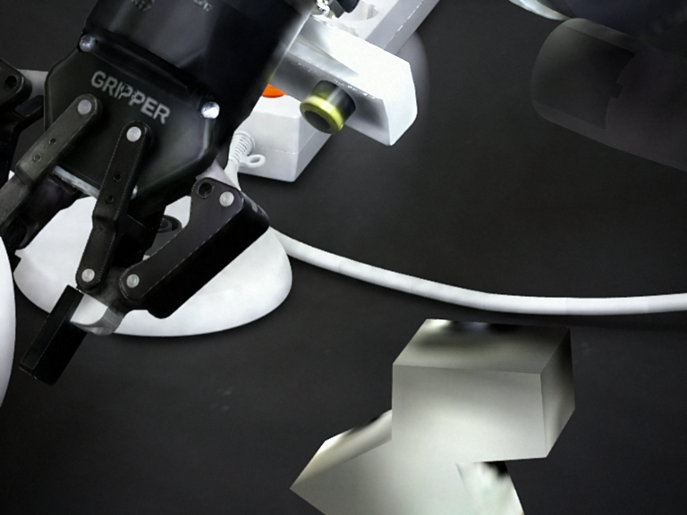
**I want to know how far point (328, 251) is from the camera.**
1.34 metres

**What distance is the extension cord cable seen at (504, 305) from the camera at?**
1.29 metres

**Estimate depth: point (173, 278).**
1.01 metres

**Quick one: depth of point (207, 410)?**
1.19 metres

